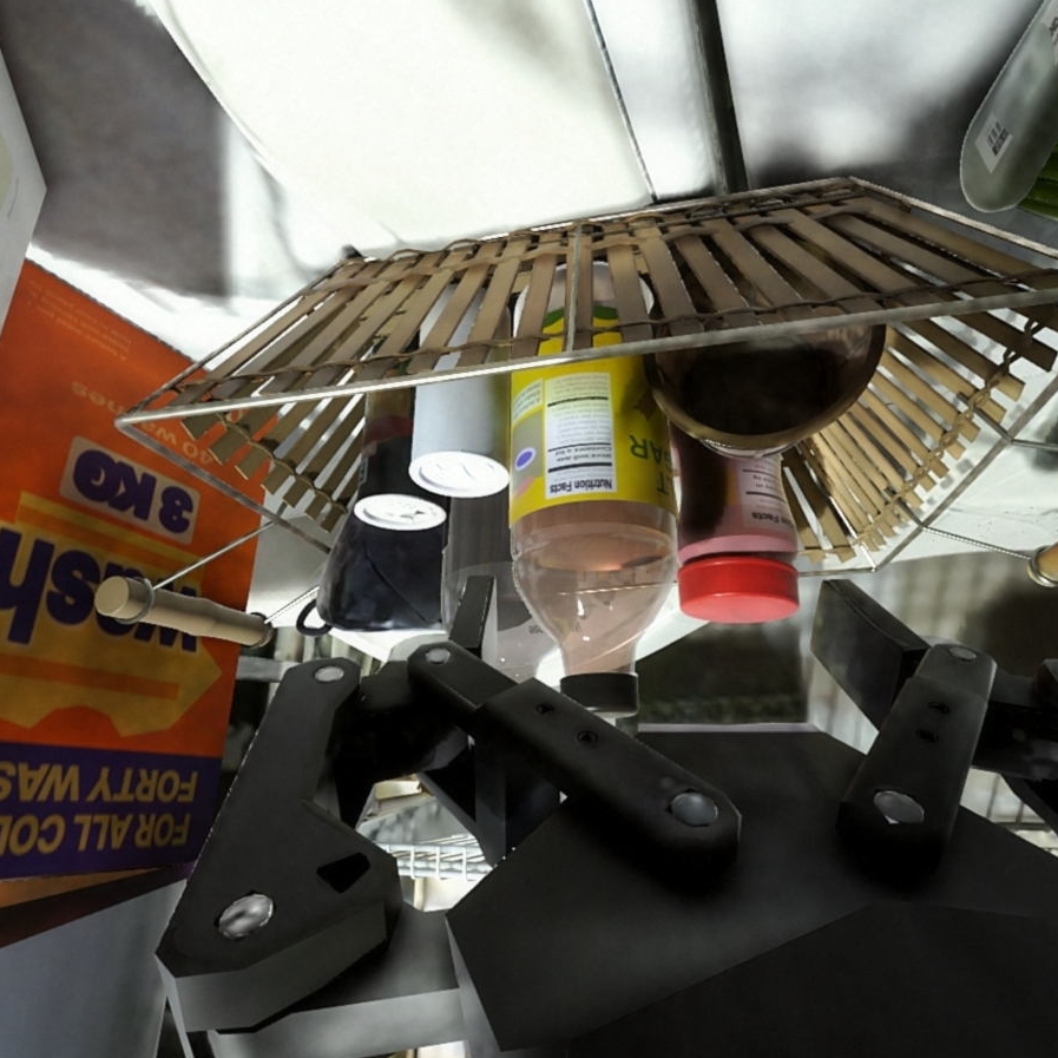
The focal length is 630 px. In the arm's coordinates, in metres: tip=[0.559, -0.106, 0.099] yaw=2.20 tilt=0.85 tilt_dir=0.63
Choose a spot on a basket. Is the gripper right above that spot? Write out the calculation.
Basket: pixel (842, 212)
Going straight down, the gripper lands at: (638, 345)
Offset right in the picture ≈ 0.081 m
Offset up in the picture ≈ -0.007 m (measured parallel to the ground, though from here the point appears above the landing spot)
Picture right, in the arm's axes = (cos(yaw), sin(yaw)) = (cos(2.20), sin(2.20)) = (-0.589, 0.808)
Picture up, in the arm's axes = (-sin(yaw), cos(yaw)) = (-0.808, -0.589)
Move = offset right × picture right + offset up × picture up = 0.081 × (-0.589, 0.808) + (-0.007) × (-0.808, -0.589) = (-0.042, 0.070) m
New position = tip + move = (0.559, -0.106) + (-0.042, 0.070) = (0.517, -0.036) m
Length of the move = √((-0.042)² + 0.070²) = 0.082 m
Lined up (within 0.02 m)? 0.082 ≥ 0.02, so no
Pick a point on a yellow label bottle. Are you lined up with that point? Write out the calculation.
Yellow label bottle: pixel (586, 447)
Going straight down, the gripper lands at: (638, 345)
Offset right in the picture ≈ -0.014 m
Offset up in the picture ≈ -0.036 m
Picture right, in the arm's axes = (cos(yaw), sin(yaw)) = (cos(2.20), sin(2.20)) = (-0.589, 0.808)
Picture up, in the arm's axes = (-sin(yaw), cos(yaw)) = (-0.808, -0.589)
Move = offset right × picture right + offset up × picture up = -0.014 × (-0.589, 0.808) + (-0.036) × (-0.808, -0.589) = (0.037, 0.010) m
New position = tip + move = (0.559, -0.106) + (0.037, 0.010) = (0.596, -0.096) m
Length of the move = √(0.037² + 0.010²) = 0.038 m
Lined up (within 0.02 m)? 0.038 ≥ 0.02, so no
